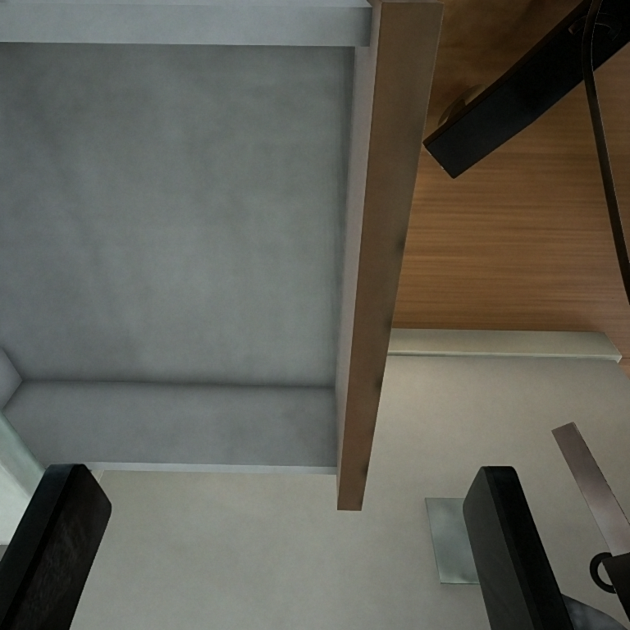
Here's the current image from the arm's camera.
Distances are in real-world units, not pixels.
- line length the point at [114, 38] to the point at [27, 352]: 27.3 cm
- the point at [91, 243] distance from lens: 26.3 cm
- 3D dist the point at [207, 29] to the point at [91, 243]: 17.4 cm
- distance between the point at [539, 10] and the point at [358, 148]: 64.5 cm
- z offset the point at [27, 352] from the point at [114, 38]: 19.2 cm
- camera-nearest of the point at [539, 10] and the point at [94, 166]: the point at [94, 166]
